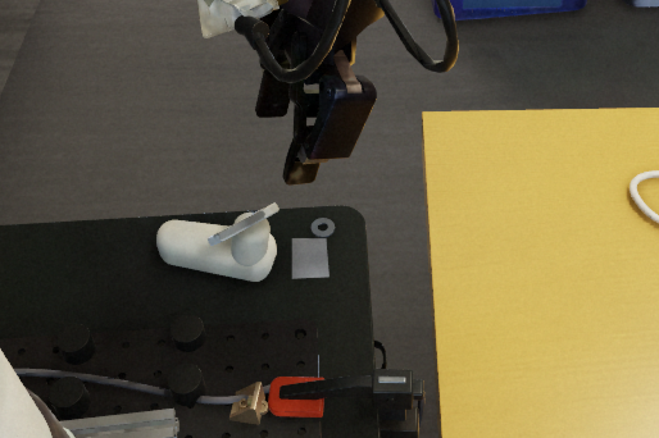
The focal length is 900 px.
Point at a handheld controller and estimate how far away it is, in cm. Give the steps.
Position in the image: (175, 241)
Endpoints: (162, 259), (274, 240)
Apparent size = sqrt((274 - 162)^2 + (259 - 240)^2) = 114 px
Real size: about 9.2 cm
Distance from the camera = focal length * real size / apparent size = 900 * 9.2 / 114 = 72.6 cm
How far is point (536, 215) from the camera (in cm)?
78.1
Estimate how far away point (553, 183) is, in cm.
80.6
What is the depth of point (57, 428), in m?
0.419
